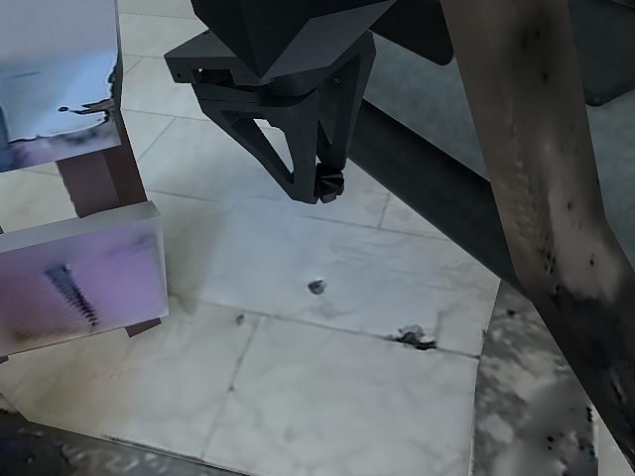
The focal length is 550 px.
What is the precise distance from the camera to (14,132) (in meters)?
0.29

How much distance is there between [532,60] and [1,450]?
425 mm

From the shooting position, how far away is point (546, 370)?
0.42 m

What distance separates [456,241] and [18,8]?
0.40 metres

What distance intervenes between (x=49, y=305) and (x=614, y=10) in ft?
1.61

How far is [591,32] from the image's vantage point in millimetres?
420

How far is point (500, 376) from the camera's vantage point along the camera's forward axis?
421mm

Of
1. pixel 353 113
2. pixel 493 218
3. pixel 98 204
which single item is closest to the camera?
pixel 353 113

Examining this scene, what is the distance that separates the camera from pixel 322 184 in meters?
0.33

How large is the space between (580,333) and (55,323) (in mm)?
346

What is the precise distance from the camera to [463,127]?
0.41 m

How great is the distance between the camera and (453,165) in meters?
0.46

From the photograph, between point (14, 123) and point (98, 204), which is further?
point (98, 204)

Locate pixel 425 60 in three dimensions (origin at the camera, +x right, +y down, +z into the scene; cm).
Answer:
(8.5, -14.0, 43.4)

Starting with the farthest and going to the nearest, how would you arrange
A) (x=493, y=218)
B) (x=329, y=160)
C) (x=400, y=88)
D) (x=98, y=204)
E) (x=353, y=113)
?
1. (x=400, y=88)
2. (x=493, y=218)
3. (x=98, y=204)
4. (x=329, y=160)
5. (x=353, y=113)

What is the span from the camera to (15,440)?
395 mm

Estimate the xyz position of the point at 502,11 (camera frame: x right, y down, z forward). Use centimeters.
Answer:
(3.9, -4.8, 11.7)

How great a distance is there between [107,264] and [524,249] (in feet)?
1.00

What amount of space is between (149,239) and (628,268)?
0.30 meters

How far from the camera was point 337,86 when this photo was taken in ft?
1.83

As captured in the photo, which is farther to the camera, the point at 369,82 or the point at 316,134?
the point at 369,82

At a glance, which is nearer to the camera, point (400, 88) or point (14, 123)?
point (14, 123)

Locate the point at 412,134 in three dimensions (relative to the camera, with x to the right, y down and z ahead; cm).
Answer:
(8.5, -9.3, 49.2)
